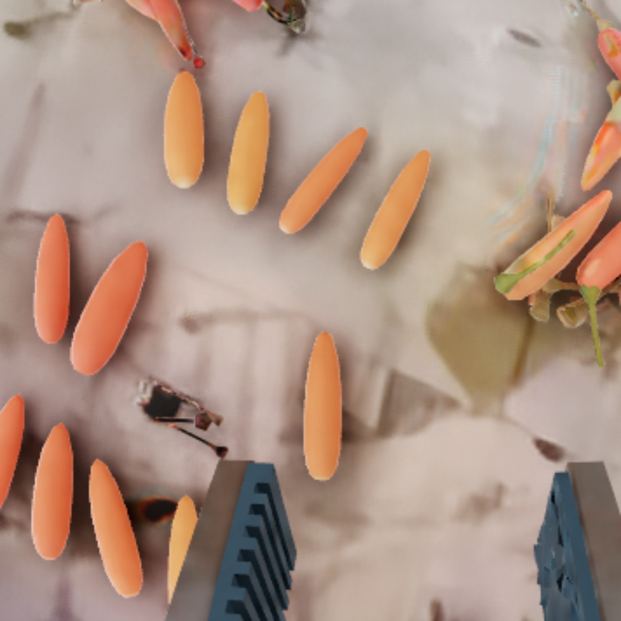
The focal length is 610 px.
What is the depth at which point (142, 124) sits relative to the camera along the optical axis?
218mm

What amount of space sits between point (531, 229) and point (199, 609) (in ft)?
0.536

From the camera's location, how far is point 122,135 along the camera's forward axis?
0.219m

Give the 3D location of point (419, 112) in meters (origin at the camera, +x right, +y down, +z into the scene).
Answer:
(0.037, -0.070, 0.204)

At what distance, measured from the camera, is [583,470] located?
0.080 m

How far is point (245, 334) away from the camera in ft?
0.656

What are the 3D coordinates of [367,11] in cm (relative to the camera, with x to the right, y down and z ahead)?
(1.8, -11.5, 21.3)

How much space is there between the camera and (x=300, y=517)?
0.188 meters

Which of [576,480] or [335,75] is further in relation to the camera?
[335,75]

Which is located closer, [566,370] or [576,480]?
[576,480]

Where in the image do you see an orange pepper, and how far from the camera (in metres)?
[114,524], 0.186 metres

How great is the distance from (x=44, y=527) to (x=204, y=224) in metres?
0.118

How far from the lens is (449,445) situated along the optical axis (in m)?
0.185

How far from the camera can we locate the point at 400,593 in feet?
0.589

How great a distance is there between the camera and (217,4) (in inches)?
8.76

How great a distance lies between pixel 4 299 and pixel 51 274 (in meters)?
0.032

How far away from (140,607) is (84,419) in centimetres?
6.9
